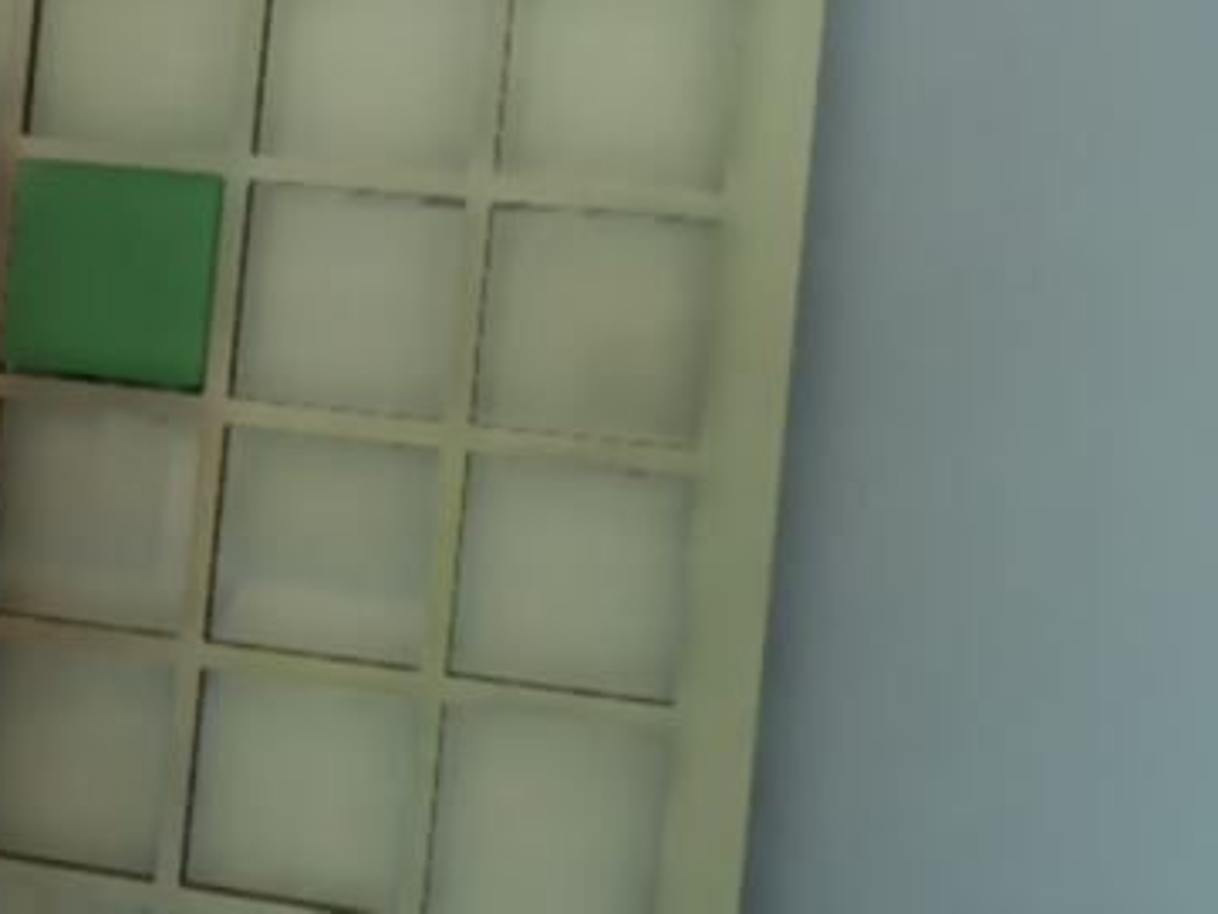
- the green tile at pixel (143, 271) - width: 2.6 cm
